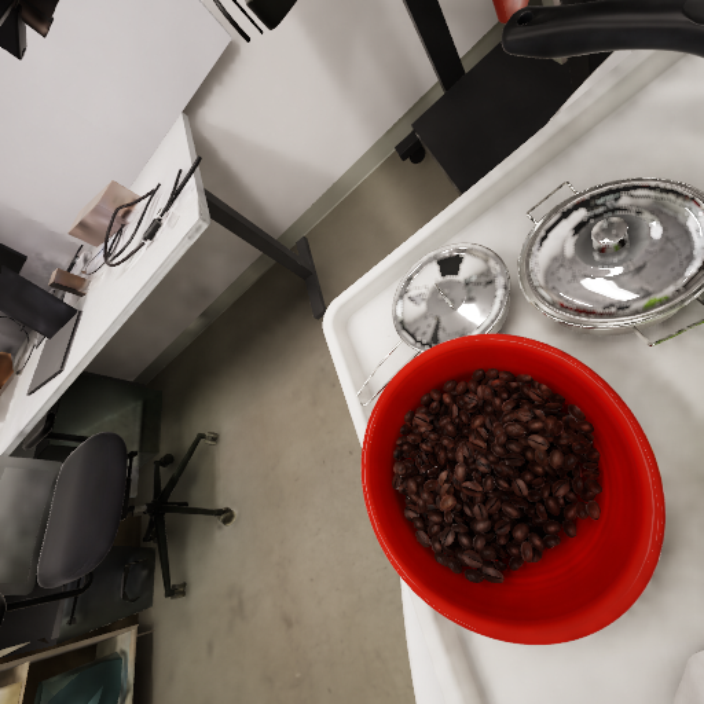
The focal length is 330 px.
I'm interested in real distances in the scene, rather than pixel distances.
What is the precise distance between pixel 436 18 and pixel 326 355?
1.19 meters

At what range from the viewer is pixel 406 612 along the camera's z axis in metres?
0.25

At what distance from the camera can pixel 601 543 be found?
171mm

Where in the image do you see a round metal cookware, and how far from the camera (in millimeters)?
(583, 271), 200 millimeters

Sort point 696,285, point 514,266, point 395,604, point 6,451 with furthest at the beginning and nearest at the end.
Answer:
point 6,451, point 395,604, point 514,266, point 696,285

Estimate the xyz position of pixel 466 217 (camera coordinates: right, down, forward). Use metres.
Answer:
(0.105, -0.122, 0.305)

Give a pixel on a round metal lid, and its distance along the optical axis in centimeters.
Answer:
[431, 290], 28.2 centimeters

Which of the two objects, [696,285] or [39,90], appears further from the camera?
[39,90]

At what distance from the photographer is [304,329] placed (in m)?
1.57

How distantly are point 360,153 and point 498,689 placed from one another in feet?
5.74

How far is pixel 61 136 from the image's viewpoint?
118.0 centimetres

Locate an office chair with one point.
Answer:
(52,545)

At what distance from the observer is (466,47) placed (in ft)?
4.34

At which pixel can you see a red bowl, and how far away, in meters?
(561, 608), 0.161 meters

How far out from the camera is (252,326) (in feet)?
6.07

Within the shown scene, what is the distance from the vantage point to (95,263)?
1.30 m

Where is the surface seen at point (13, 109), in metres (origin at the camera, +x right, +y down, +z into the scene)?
(-1.106, -0.792, 1.091)

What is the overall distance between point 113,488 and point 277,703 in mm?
900

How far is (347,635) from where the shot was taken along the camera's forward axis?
1.01 meters

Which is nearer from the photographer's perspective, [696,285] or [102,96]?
[696,285]

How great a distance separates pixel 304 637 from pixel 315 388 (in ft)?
2.75
